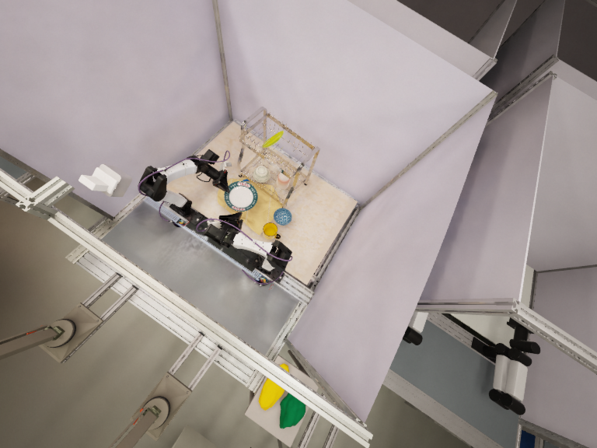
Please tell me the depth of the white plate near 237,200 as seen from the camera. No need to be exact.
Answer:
1.29 m
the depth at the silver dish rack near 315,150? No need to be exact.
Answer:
1.16 m
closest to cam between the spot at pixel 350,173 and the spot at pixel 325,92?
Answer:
the spot at pixel 325,92
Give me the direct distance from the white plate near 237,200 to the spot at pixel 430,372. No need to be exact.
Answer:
1.54 m
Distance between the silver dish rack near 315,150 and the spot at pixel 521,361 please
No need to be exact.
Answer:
1.61 m
